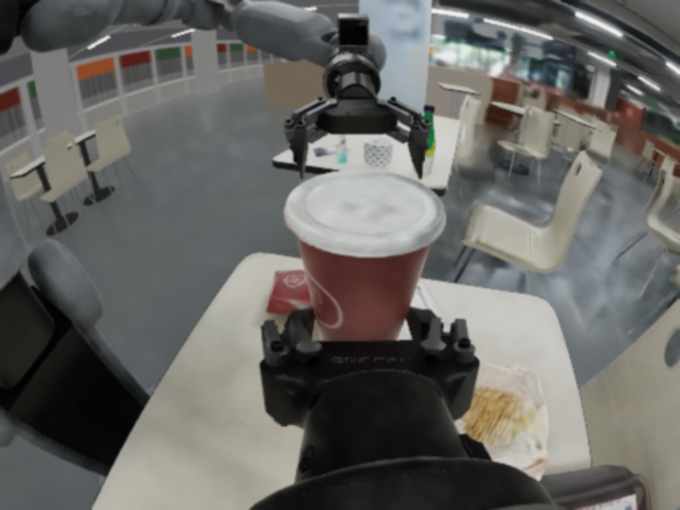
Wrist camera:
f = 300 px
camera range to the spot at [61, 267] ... 24.3 cm.
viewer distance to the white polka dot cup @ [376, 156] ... 84.9 cm.
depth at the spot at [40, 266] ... 22.5 cm.
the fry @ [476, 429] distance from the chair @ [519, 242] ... 111.8 cm.
